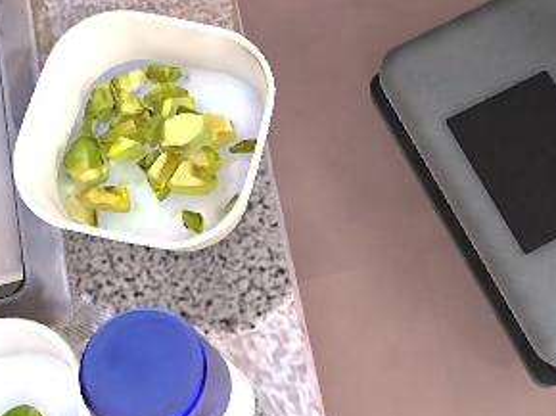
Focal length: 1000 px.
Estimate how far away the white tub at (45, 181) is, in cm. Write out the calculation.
Real size ≈ 13.1 cm
Opposite edges: (118, 239), (168, 17)
Size in the image = √((168 − 118)² + (239 − 17)²) = 228 px
Depth = focal length × real size ÷ size in the image = 1000 × 13.1 ÷ 228 = 57.5 cm
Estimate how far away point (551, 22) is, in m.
1.315
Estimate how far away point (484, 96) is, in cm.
127.9
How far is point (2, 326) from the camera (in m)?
0.513
